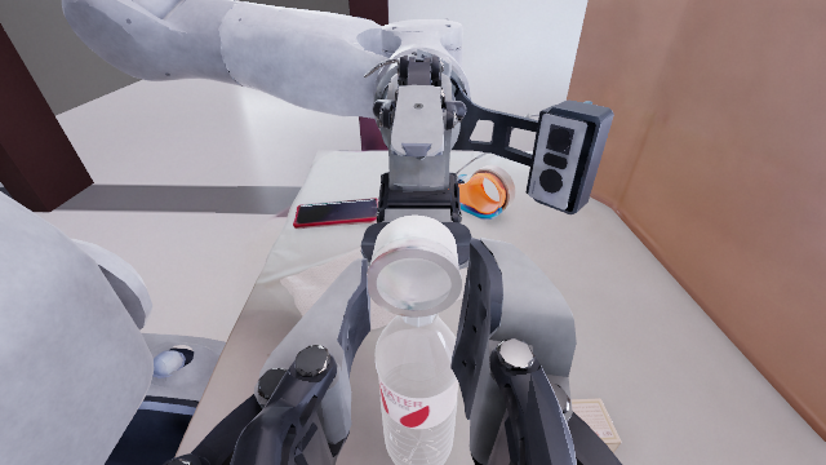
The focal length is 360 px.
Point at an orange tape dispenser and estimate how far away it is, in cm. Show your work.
Position in the image: (505, 185)
Edges: (486, 165), (486, 219)
Apparent span = 219 − 165 = 54 px
Physical span ≈ 10.5 cm
Distance from the camera = focal length × physical span / apparent span = 360 × 10.5 / 54 = 70.0 cm
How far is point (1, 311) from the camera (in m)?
0.207
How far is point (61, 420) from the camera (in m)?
0.241
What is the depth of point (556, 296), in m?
0.084
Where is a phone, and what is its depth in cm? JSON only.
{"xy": [337, 216], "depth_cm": 72.0}
